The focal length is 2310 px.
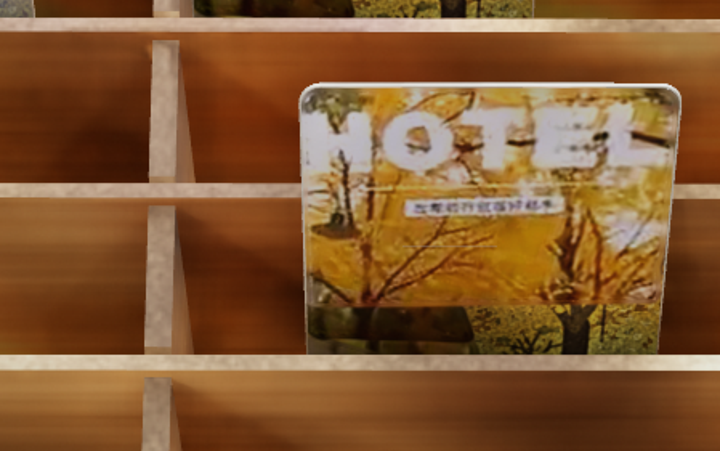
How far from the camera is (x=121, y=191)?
1.112ft

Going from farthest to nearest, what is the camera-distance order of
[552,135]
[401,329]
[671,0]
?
[671,0] → [401,329] → [552,135]

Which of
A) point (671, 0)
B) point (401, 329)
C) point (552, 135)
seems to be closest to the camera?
point (552, 135)

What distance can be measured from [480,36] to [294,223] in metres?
0.039

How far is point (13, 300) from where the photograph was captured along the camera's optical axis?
0.361 m

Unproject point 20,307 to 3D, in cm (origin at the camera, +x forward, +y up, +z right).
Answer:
(36.2, -1.3, -5.3)

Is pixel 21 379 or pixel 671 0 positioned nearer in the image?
pixel 21 379

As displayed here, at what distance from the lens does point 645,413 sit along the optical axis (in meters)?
0.341

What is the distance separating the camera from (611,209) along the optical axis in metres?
0.337

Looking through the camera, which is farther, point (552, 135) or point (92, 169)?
point (92, 169)

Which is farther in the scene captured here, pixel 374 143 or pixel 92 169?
pixel 92 169

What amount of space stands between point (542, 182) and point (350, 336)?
0.133 ft

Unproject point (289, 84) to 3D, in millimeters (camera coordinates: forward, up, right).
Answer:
(354, 22, -11)

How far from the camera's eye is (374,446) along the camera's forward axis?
13.76 inches

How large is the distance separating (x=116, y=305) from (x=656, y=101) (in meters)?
0.093

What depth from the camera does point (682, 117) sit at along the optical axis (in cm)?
36.0

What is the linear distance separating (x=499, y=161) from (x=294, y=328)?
53mm

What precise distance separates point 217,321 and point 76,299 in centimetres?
2.2

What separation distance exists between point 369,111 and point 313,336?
0.139 ft

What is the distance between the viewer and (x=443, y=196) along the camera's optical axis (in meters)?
0.335

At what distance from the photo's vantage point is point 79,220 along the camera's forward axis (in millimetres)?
343

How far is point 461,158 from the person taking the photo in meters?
0.331

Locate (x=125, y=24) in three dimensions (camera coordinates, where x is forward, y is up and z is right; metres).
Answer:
(0.345, 0.030, -0.035)
